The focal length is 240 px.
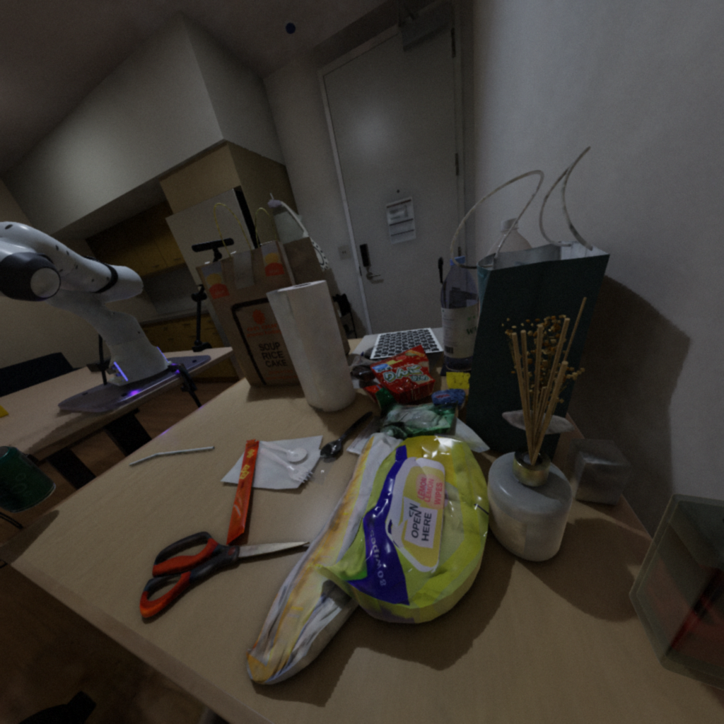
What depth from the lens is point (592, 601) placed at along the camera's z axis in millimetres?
206

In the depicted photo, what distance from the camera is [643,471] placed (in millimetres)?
262

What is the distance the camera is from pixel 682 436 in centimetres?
21.4

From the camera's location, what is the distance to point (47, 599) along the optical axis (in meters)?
1.041

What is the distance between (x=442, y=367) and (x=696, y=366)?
0.435 meters

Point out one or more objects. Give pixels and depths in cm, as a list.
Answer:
- yellow plastic pack [409, 571]: 22.5 cm
- brown paper bag [236, 293]: 64.4 cm
- reed diffuser [518, 492]: 22.2 cm
- small box [604, 459]: 25.3 cm
- scissors [227, 556]: 29.2 cm

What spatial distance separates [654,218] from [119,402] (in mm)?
1217

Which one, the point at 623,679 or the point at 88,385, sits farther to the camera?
the point at 88,385

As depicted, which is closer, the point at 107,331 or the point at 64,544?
the point at 64,544

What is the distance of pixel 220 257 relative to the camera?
43.38 inches

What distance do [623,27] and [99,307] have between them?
4.301 feet

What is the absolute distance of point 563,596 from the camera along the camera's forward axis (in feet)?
0.694

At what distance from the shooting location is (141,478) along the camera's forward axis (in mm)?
475

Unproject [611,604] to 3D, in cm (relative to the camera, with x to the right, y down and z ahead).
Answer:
(21.2, 20.7, 20.2)

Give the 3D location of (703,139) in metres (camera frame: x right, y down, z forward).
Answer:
(0.268, -0.174, 0.186)

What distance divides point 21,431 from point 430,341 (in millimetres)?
1307

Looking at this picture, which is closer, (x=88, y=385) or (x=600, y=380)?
(x=600, y=380)

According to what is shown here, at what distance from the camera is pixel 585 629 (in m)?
0.193
